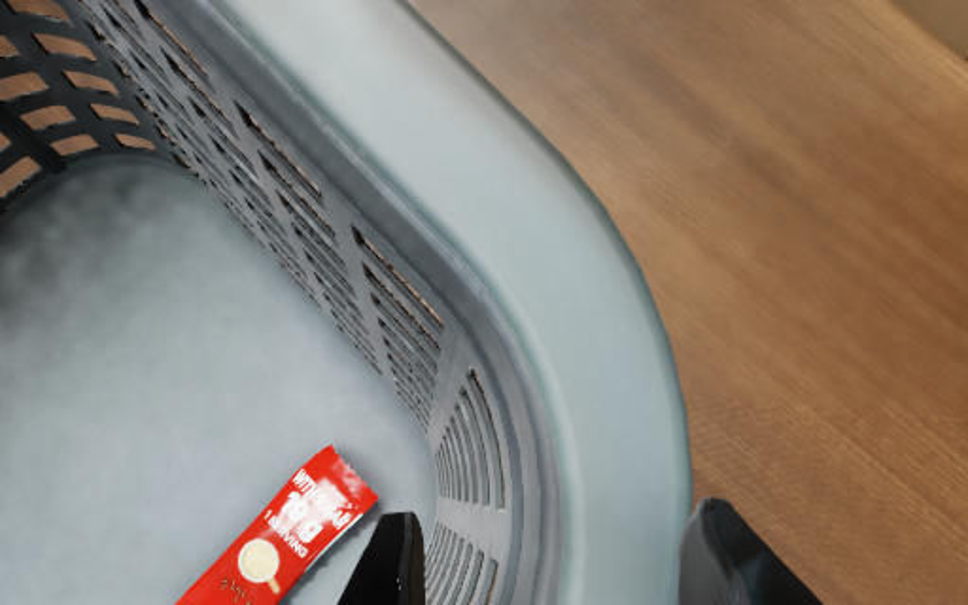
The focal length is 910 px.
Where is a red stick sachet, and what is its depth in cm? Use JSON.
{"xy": [307, 503], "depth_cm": 36.2}
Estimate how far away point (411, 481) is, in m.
0.372
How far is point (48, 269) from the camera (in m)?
0.392
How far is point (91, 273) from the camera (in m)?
0.391
